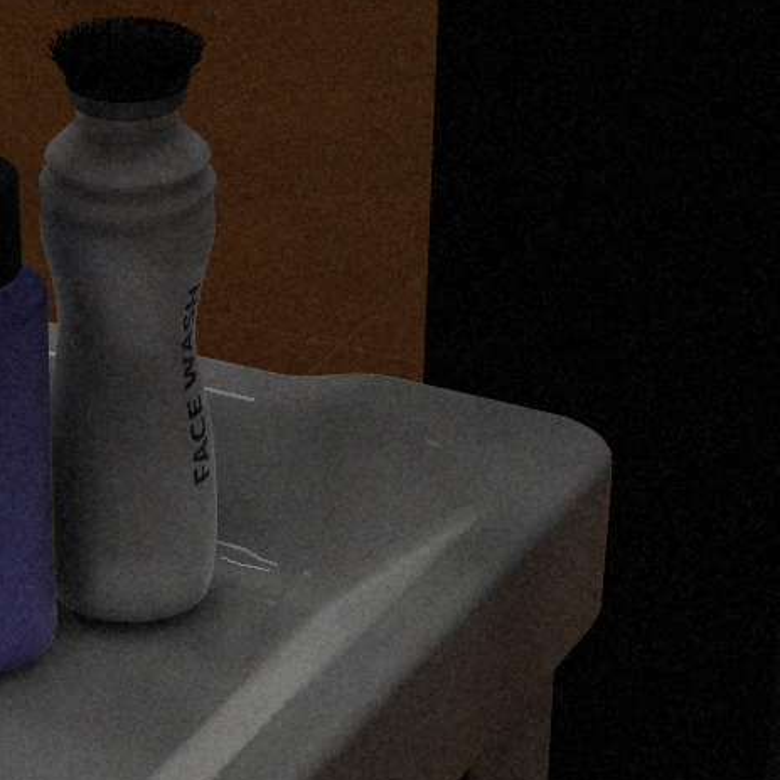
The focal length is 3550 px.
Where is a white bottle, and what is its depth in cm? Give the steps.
Pixel: (127, 251)
Endpoints: (54, 365), (198, 365)
Apparent size = 198 - 54 = 144 px
Physical size: about 3.4 cm
Distance from the camera = focal length * physical size / apparent size = 3550 * 3.4 / 144 = 83.8 cm
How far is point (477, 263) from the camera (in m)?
1.272
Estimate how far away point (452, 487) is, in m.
0.846
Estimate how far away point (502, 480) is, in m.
0.836
